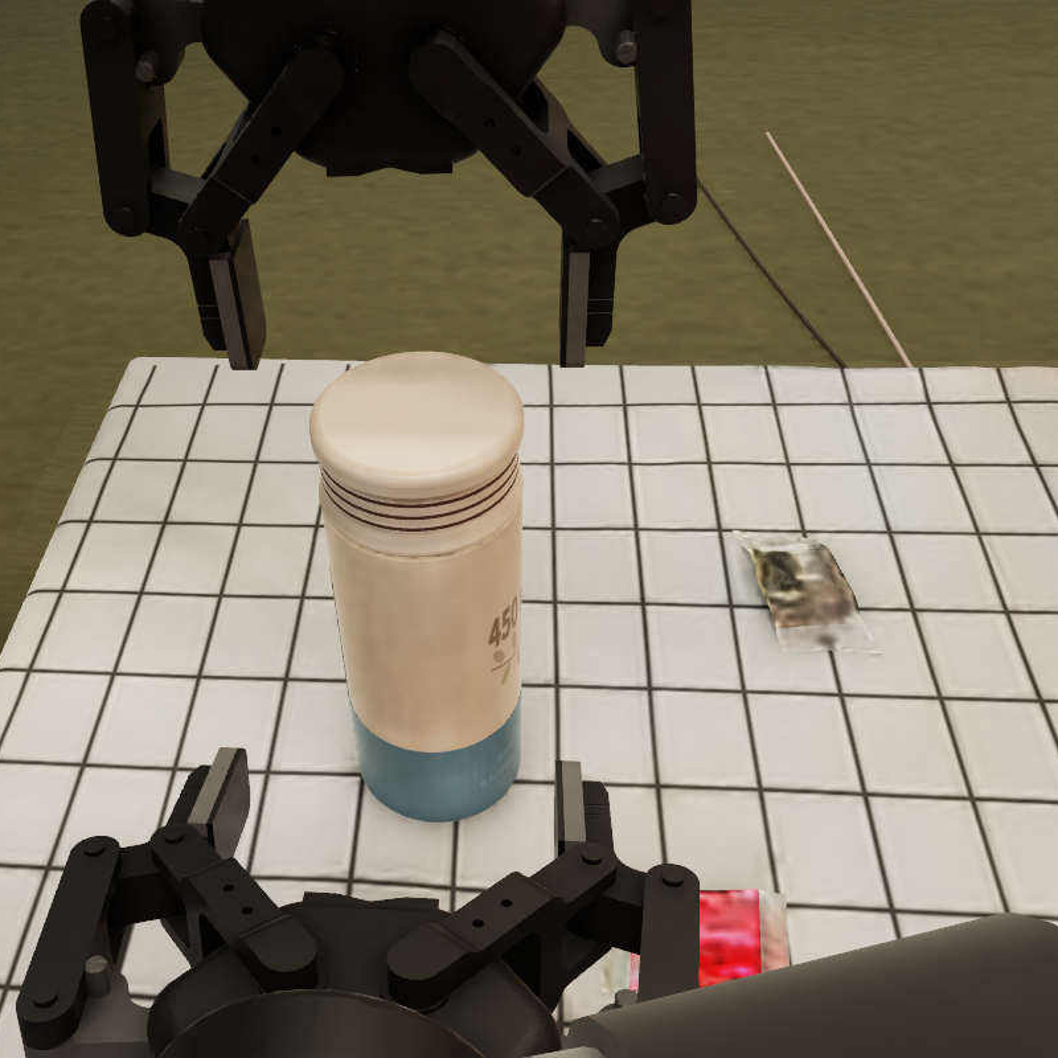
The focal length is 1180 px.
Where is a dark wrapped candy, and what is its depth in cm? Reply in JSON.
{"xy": [794, 564], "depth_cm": 52.1}
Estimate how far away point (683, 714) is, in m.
0.476
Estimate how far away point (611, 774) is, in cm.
45.8
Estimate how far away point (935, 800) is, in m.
0.438
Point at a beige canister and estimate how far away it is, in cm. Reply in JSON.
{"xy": [429, 692], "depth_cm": 39.3}
